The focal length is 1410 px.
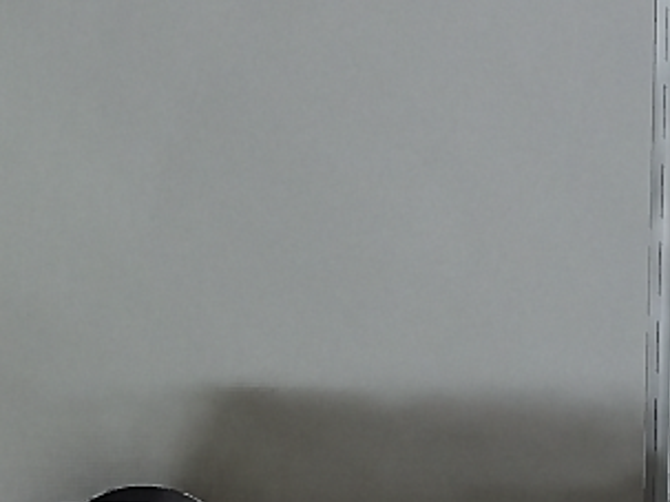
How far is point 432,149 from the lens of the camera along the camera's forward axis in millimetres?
110

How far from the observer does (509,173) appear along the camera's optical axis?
109 millimetres

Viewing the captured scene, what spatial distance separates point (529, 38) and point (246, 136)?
0.078ft

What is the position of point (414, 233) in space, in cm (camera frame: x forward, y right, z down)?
(11.1, 0.6, -0.1)

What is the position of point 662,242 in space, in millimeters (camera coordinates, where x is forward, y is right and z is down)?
(107, 25, -1)

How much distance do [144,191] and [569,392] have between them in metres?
0.04

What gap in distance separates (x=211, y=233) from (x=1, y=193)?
0.71 inches

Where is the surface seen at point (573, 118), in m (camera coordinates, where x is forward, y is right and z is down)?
(0.107, 0.018, -0.010)

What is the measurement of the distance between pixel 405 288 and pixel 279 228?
1.1 centimetres

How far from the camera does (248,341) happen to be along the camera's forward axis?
115mm

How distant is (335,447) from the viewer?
0.11 meters

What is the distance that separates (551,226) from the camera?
10.8 cm

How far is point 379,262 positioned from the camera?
4.40 inches

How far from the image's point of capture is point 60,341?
0.388 feet

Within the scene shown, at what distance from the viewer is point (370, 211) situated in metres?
0.11

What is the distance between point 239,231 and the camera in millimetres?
114
